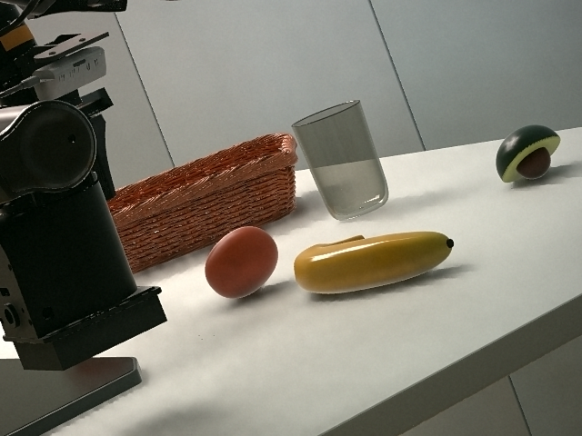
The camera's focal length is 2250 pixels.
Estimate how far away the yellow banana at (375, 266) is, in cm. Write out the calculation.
Real size ≈ 3.7 cm
Endpoints: (370, 238), (379, 286)
Size in the image = sqrt((379 - 370)^2 + (286 - 238)^2) = 49 px
Distance from the camera = focal length * real size / size in the image = 2250 * 3.7 / 49 = 169.9 cm
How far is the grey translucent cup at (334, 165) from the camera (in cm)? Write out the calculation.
Real size ≈ 6.4 cm
Endpoints: (312, 174), (376, 149)
Size in the image = sqrt((376 - 312)^2 + (174 - 149)^2) = 69 px
Distance from the camera = focal length * real size / size in the image = 2250 * 6.4 / 69 = 208.7 cm
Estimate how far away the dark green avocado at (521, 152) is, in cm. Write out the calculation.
Real size ≈ 4.5 cm
Endpoints: (501, 144), (550, 164)
Size in the image = sqrt((550 - 501)^2 + (164 - 144)^2) = 53 px
Distance from the camera = focal length * real size / size in the image = 2250 * 4.5 / 53 = 191.0 cm
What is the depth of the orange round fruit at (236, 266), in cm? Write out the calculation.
Real size ≈ 6.5 cm
Endpoints: (213, 290), (269, 234)
Size in the image = sqrt((269 - 213)^2 + (290 - 234)^2) = 79 px
Distance from the camera = focal length * real size / size in the image = 2250 * 6.5 / 79 = 185.1 cm
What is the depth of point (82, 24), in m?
2.817
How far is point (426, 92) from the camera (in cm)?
247.4
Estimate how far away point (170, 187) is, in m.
2.372
